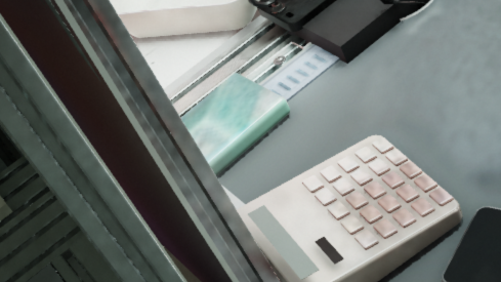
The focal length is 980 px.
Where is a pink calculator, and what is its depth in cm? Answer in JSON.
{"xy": [333, 255], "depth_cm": 70.8}
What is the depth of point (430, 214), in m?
0.718
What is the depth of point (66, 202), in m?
0.545
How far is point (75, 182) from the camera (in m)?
0.554
